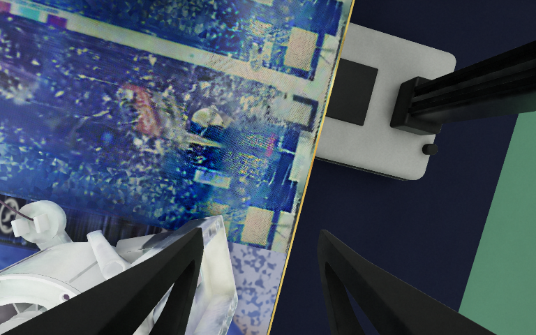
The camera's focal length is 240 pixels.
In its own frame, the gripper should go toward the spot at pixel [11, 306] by 8 inches to the left and 4 inches down.
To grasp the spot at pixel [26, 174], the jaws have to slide left.
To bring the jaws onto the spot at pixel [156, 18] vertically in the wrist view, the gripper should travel 5 inches up.
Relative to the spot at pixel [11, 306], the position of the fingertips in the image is higher.
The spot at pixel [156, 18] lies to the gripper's left.
